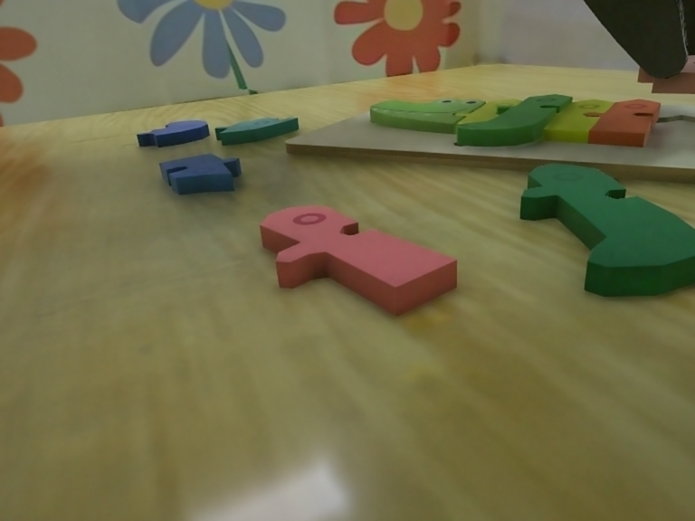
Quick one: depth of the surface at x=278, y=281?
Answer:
~13.7 cm
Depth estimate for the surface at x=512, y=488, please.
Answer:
~7.2 cm
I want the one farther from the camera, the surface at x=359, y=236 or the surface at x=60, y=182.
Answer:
the surface at x=60, y=182
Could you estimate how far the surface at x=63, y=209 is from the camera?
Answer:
~21.4 cm
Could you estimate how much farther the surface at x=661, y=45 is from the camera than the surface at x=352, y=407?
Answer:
~9.3 cm
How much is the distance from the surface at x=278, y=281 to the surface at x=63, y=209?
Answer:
~12.7 cm
